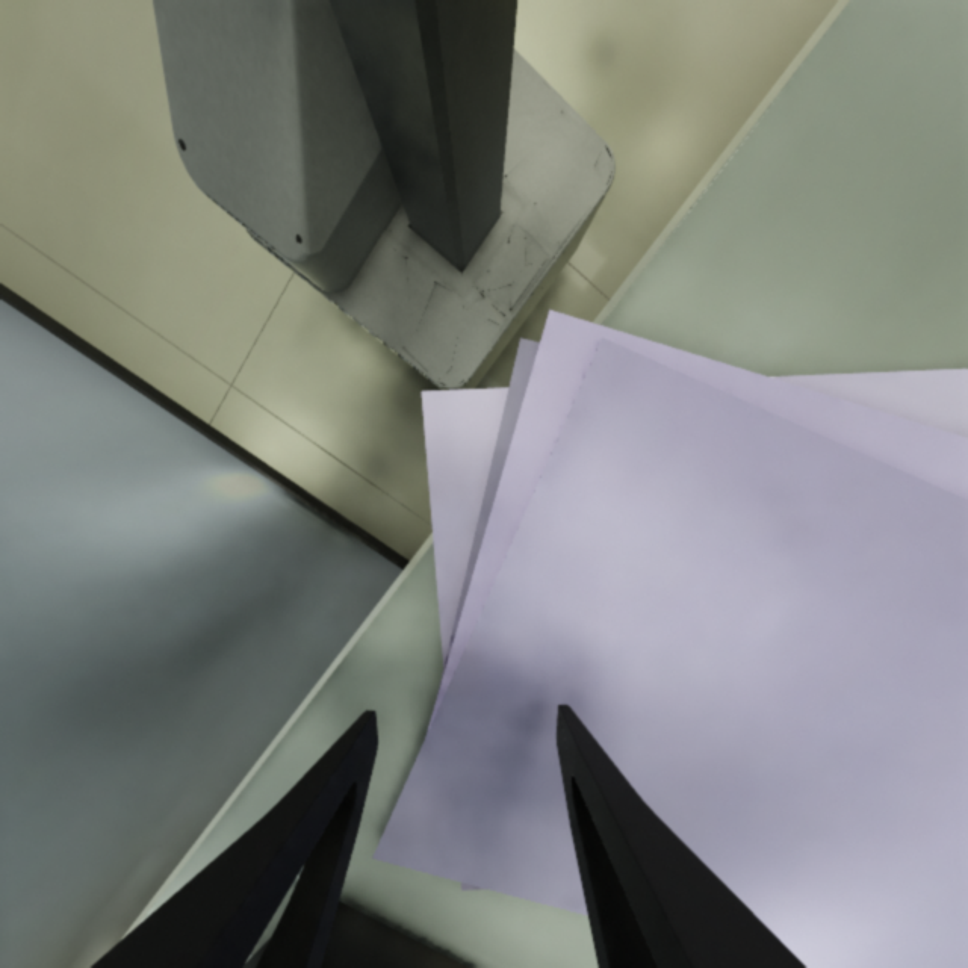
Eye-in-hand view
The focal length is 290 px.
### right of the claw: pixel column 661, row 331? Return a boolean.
true

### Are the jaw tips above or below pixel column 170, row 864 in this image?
above

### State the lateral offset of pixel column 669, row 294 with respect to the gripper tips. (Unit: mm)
right by 57 mm

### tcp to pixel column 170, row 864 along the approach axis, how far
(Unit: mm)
about 118 mm

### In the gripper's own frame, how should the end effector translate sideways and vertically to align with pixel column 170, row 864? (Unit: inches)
left by 11.1 in, down by 12.0 in

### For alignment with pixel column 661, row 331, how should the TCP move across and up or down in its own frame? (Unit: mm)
right by 57 mm, up by 117 mm

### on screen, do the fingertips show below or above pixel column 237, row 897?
above

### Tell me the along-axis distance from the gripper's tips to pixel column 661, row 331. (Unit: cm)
about 1.7 cm

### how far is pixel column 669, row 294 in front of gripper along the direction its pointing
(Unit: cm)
about 1.7 cm

